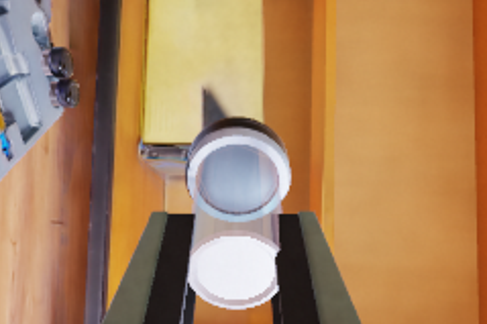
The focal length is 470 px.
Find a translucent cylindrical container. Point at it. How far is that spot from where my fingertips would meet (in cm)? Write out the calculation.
Where the fingertips would meet: at (233, 247), depth ≈ 13.3 cm
Translucent cylindrical container: at (235, 188), depth ≈ 12.7 cm
Forward = object depth - fingertip depth = 12.7 - 13.3 = -0.6 cm
Right of the fingertips ≈ 0.1 cm
Down from the fingertips ≈ -1.7 cm
Straight-line distance = √(forward² + right² + down²) = √((-0.6)² + 0.1² + (-1.7)²) = 1.8 cm
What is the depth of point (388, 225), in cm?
101.1
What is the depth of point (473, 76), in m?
1.02
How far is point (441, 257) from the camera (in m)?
0.99
